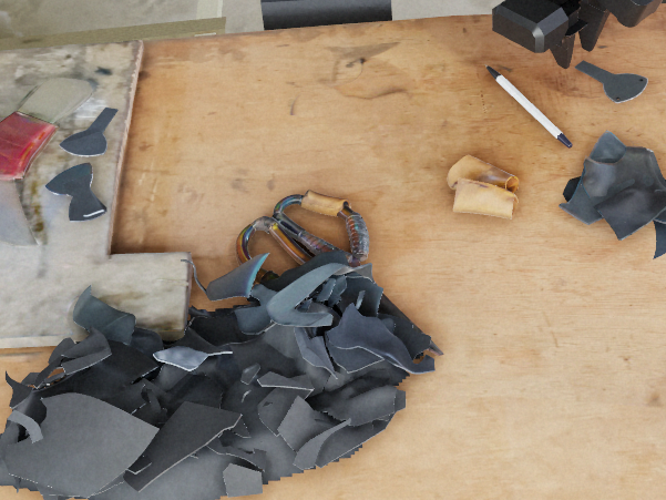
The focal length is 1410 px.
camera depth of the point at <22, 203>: 129 cm
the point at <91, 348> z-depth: 113 cm
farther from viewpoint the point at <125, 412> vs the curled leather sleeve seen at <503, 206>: the curled leather sleeve seen at <503, 206>
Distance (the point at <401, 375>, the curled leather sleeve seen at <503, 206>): 20 cm
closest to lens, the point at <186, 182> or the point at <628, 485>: the point at <628, 485>
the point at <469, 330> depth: 116 cm
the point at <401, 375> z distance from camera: 113 cm
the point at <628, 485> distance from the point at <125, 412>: 38 cm
